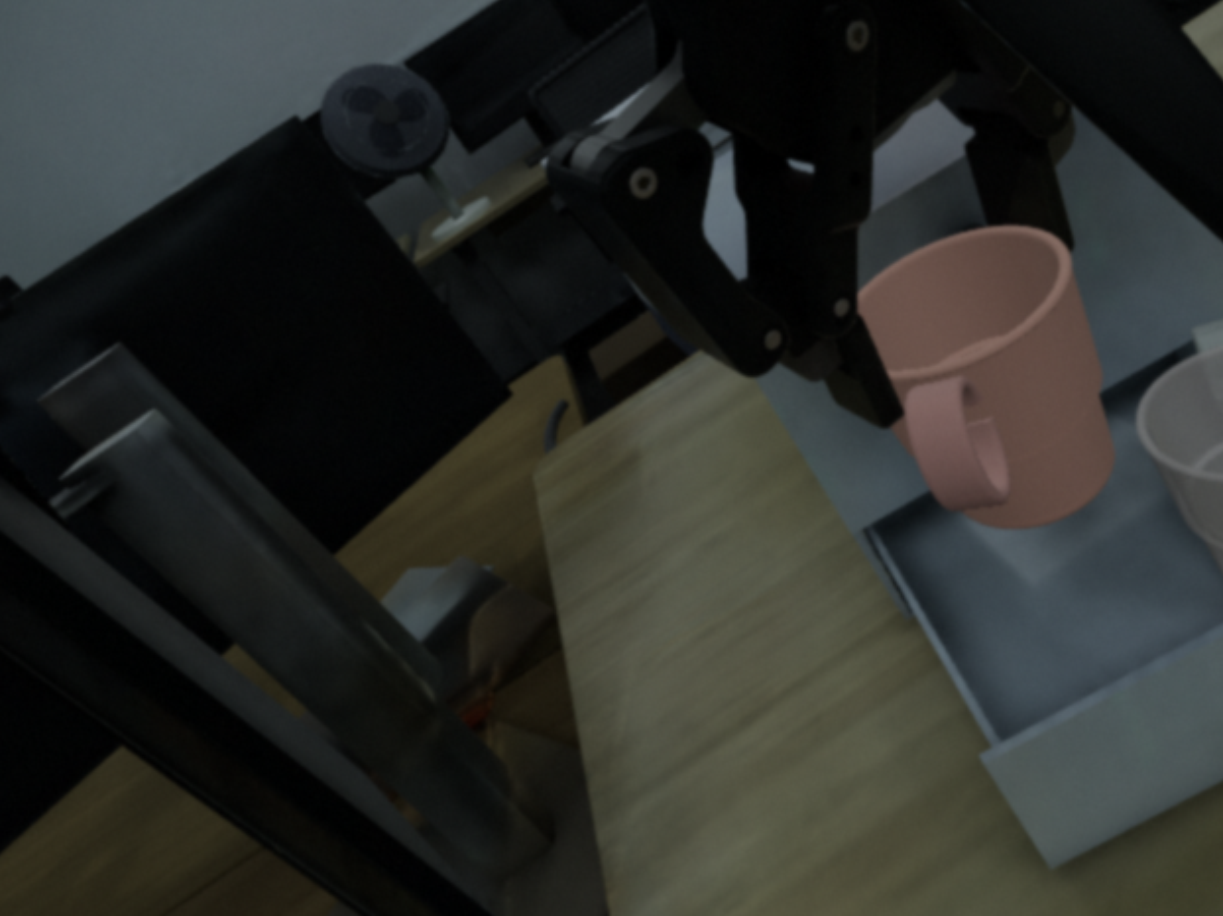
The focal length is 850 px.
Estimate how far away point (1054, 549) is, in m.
0.327
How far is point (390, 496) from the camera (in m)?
0.857
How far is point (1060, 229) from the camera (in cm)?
22.2
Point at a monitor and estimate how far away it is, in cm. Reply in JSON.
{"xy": [85, 639], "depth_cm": 20.5}
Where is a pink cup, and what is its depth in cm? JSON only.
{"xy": [946, 307], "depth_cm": 25.3}
